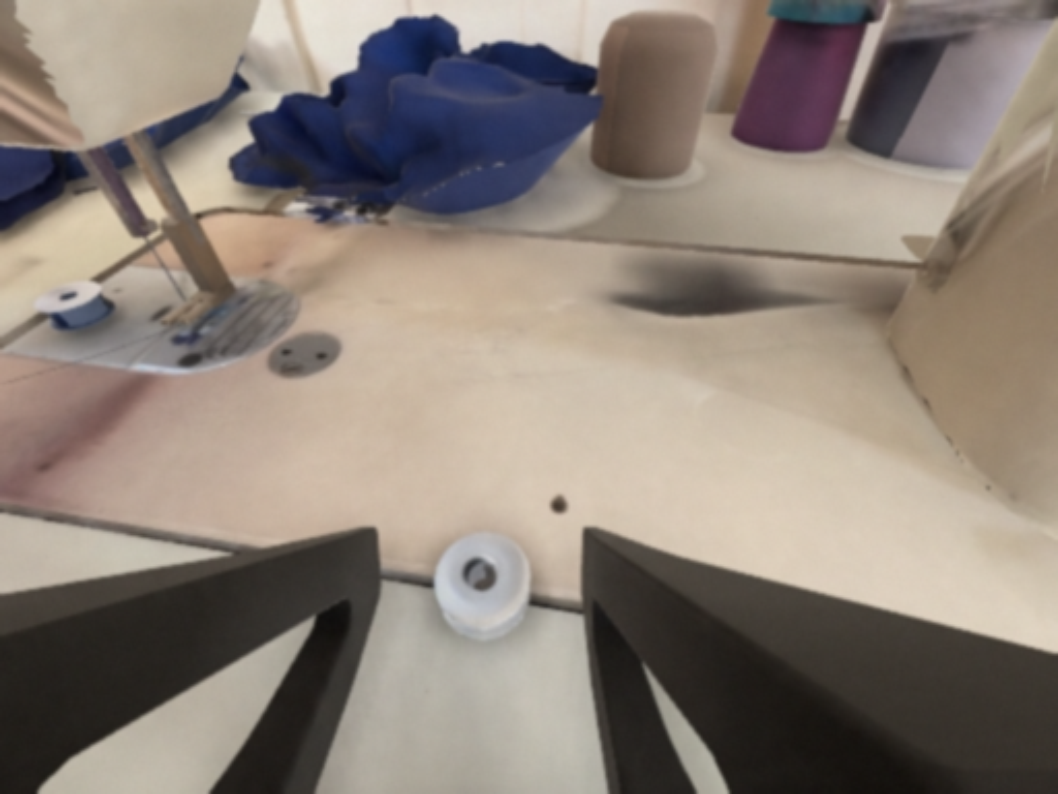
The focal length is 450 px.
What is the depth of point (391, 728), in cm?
8.8
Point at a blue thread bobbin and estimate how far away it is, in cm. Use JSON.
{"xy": [79, 304], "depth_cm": 17.0}
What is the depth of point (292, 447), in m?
0.137
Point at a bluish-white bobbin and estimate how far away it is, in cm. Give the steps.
Location: (511, 590)
Endpoints: (461, 539), (507, 632)
Apparent size = sqrt((507 - 461)^2 + (632 - 539)^2) = 104 px
Real size: about 2.2 cm
Distance from the camera = focal length * real size / apparent size = 450 * 2.2 / 104 = 9.5 cm
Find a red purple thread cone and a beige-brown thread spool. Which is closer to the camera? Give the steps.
Red purple thread cone: at (808, 108), depth: about 29.6 cm
Beige-brown thread spool: at (643, 116), depth: about 25.2 cm
Comparison: 25.2 < 29.6
Answer: beige-brown thread spool
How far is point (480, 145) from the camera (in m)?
0.216
